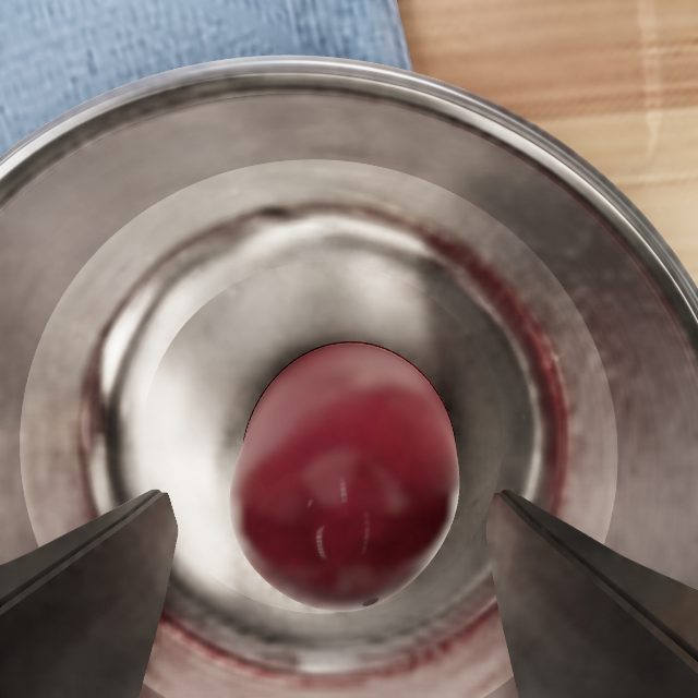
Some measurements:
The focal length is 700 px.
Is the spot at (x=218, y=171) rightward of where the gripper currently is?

No.

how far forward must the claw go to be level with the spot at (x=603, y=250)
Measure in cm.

It's 0.9 cm.

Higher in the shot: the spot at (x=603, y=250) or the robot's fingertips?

The spot at (x=603, y=250) is higher in the shot.

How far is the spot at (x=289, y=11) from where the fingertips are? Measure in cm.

Around 8.3 cm, I'd say.

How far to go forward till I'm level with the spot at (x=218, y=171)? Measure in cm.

Estimated 3.3 cm.

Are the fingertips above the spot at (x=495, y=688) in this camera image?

Yes.

